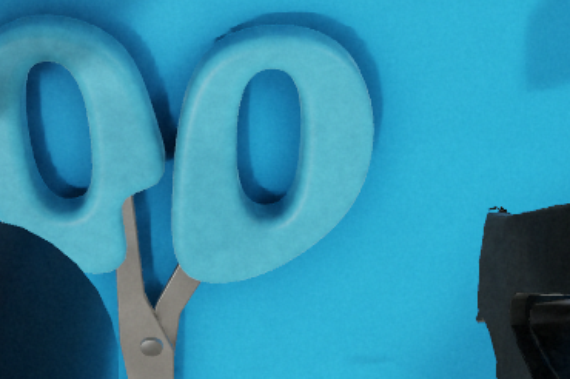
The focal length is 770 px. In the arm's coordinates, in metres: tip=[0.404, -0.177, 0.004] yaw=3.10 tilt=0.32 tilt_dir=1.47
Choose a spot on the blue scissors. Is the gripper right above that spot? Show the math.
Blue scissors: at (125, 145)
Spot straight below the gripper: (165, 117)
Error right in the image ≈ -0.007 m
Error up in the image ≈ -0.001 m
Image right, in the arm's axes = (cos(yaw), sin(yaw)) = (cos(3.10), sin(3.10)) = (-0.999, 0.042)
Image up, in the arm's axes = (-sin(yaw), cos(yaw)) = (-0.042, -0.999)
Move = error right × image right + error up × image up = -0.007 × (-0.999, 0.042) + (-0.001) × (-0.042, -0.999) = (0.007, 0.001) m
New position = tip + move = (0.404, -0.177) + (0.007, 0.001) = (0.411, -0.176) m
Distance to move = √(0.007² + 0.001²) = 0.007 m
Lined up (within 0.02 m)? 0.007 < 0.02, so yes
